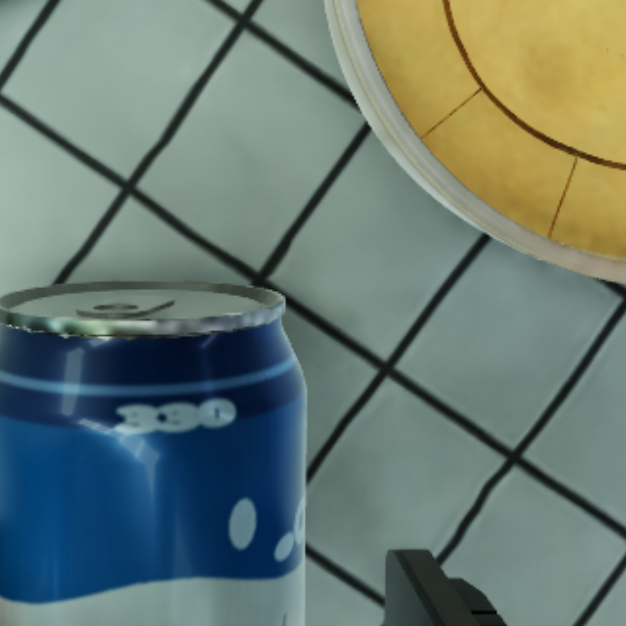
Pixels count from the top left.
**Question:** How far does the camera sit from point [208, 398]?
**Answer:** Seen from the camera, point [208, 398] lies at a depth of 11.5 centimeters.

**Question:** Please determine how far apart point [208, 398] and point [491, 40] are.
**Answer:** The direct distance between point [208, 398] and point [491, 40] works out to 8.0 centimeters.

**Question:** If you stretched a string from point [542, 126] straight to point [200, 568], how long would it be?
**Answer:** The Euclidean distance from point [542, 126] to point [200, 568] measures 9.4 centimeters.

**Question:** How far do you reckon point [198, 321] is from point [447, 159]?
**Answer:** The Euclidean distance from point [198, 321] to point [447, 159] measures 5.3 centimeters.

**Question:** Is point [542, 126] in excess of 7.6 centimeters from the lens?
**Answer:** yes

**Question:** How far does the camera sit from point [198, 321]?
**Answer:** The distance between the lens and point [198, 321] is 11.5 centimeters.

**Question:** What's the depth of point [491, 40] in this frame?
**Answer:** The distance from the camera to point [491, 40] comes out to 13.4 centimeters.

